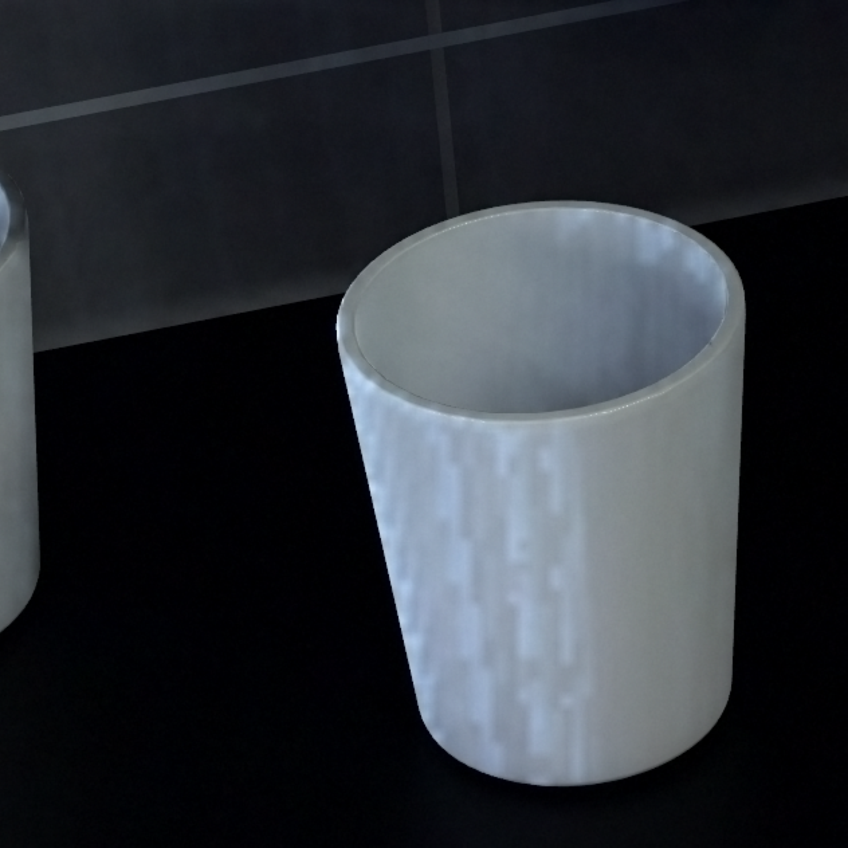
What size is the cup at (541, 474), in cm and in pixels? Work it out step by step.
Physical size ≈ 12.3 cm
Edge pixels: (541, 201), (541, 785)
Size in the image = 785 − 201 = 584 px
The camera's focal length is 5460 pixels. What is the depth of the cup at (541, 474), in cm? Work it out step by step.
Distance from the camera = focal length × physical size ÷ size in the image = 5460 × 12.3 ÷ 584 = 115.0 cm
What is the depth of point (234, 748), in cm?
117.9
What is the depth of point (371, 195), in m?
1.31
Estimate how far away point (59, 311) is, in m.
1.31
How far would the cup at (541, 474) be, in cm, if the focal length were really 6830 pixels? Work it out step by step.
Distance from the camera = focal length × physical size ÷ size in the image = 6830 × 12.3 ÷ 584 = 143.9 cm
